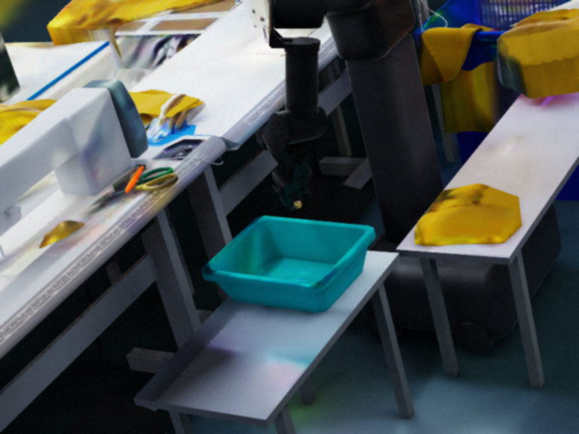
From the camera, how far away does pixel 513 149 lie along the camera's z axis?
365.2 cm

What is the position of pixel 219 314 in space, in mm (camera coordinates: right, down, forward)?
(-173, 239, 3257)

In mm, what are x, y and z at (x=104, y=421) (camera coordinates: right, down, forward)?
(-491, 543, 3528)

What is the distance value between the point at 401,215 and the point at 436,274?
1.056 ft

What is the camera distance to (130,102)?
3335 mm

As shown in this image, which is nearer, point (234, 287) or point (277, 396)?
point (277, 396)

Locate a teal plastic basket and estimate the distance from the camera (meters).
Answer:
(257,273), 3.378 meters

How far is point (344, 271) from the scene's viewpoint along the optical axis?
3.132 m

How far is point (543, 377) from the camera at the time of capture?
3450mm

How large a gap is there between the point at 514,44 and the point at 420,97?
0.410m

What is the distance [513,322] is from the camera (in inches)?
140.89

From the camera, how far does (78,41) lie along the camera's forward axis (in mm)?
4487

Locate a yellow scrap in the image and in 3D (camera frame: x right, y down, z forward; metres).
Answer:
(54, 233), at (-0.553, 0.038, 3.130)

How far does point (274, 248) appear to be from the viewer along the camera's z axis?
342.3 cm

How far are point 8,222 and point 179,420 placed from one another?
60.6 centimetres

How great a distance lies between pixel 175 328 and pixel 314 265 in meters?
0.618

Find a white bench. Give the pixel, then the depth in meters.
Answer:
[541,132], 3.700 meters

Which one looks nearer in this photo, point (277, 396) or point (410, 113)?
point (277, 396)

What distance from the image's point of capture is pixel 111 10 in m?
4.529

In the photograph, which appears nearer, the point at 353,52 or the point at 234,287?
the point at 234,287
